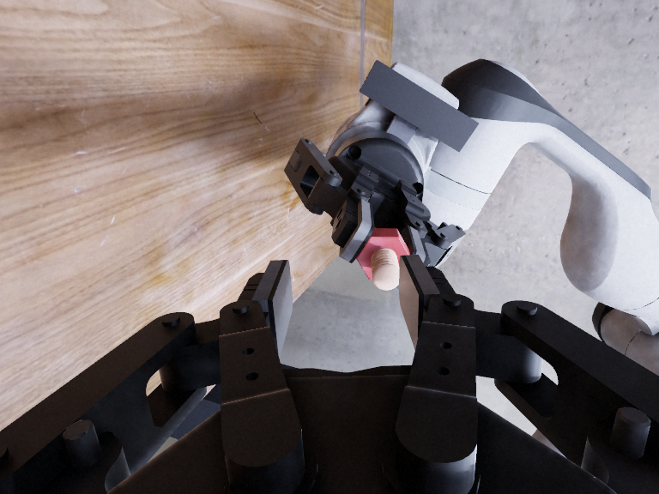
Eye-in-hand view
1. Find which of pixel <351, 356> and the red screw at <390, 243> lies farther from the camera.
pixel <351, 356>
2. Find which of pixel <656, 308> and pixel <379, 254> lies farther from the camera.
pixel <656, 308>
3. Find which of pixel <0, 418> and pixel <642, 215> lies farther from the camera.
pixel <642, 215>
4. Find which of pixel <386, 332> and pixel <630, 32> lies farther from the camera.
pixel <386, 332>
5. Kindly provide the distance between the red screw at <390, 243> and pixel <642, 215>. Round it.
0.38 m
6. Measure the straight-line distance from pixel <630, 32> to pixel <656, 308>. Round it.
0.63 m
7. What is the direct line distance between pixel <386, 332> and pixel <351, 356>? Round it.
0.16 m
